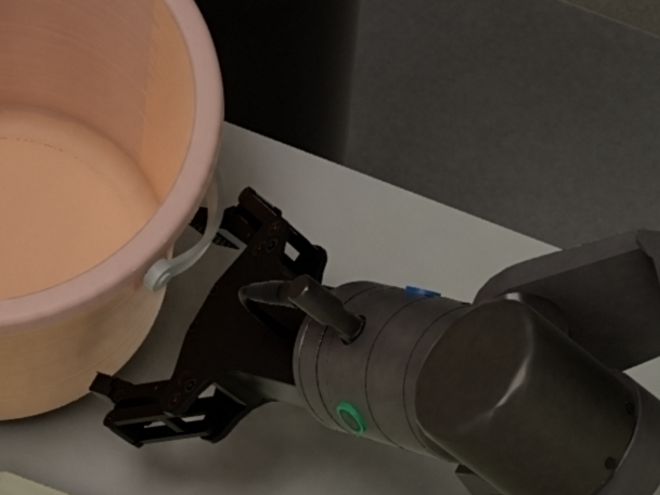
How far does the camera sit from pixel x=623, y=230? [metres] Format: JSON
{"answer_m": 2.11}
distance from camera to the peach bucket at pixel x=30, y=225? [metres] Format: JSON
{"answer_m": 1.55}
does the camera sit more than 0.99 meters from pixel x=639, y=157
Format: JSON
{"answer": true}
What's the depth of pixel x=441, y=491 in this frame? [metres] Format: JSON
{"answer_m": 1.51}
